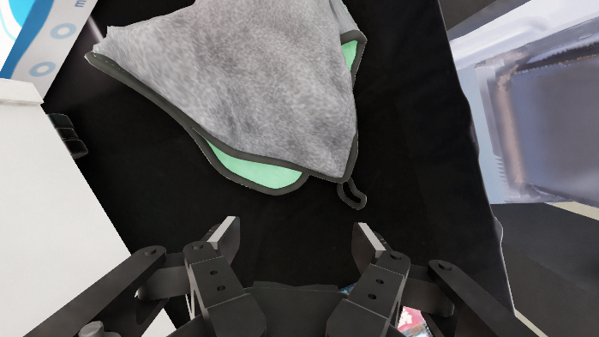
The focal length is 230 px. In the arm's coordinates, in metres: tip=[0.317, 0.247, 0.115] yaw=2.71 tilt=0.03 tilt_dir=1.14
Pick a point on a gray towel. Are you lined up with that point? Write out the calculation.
Gray towel: at (224, 61)
Going straight down, the gripper lands at: (296, 191)
Gap right in the picture ≈ -0.068 m
Gap up in the picture ≈ 0.119 m
Picture right, in the arm's axes = (cos(yaw), sin(yaw)) = (cos(2.71), sin(2.71)) = (-0.908, 0.418)
Picture up, in the arm's axes = (-sin(yaw), cos(yaw)) = (-0.418, -0.908)
Move = gap right × picture right + gap up × picture up = -0.068 × (-0.908, 0.418) + 0.119 × (-0.418, -0.908) = (0.012, -0.136) m
Target = tip + move = (0.317, 0.247) + (0.012, -0.136) = (0.329, 0.111) m
Distance to move = √(0.012² + (-0.136)²) = 0.137 m
Lined up (within 0.02 m)? 0.137 ≥ 0.02, so no
